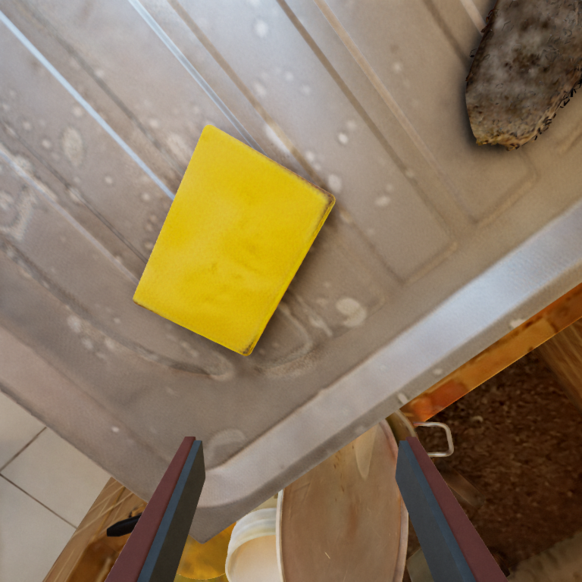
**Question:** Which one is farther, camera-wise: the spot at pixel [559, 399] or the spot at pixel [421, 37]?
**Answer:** Between the spot at pixel [559, 399] and the spot at pixel [421, 37], the object deeper in the scene is the spot at pixel [559, 399].

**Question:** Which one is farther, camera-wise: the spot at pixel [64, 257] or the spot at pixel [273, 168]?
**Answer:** Between the spot at pixel [64, 257] and the spot at pixel [273, 168], the object deeper in the scene is the spot at pixel [64, 257].

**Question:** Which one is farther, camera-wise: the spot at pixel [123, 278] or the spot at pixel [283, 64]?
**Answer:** Between the spot at pixel [123, 278] and the spot at pixel [283, 64], the object deeper in the scene is the spot at pixel [123, 278].

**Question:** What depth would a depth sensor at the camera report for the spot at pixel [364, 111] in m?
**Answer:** The spot at pixel [364, 111] is at a depth of 0.165 meters.

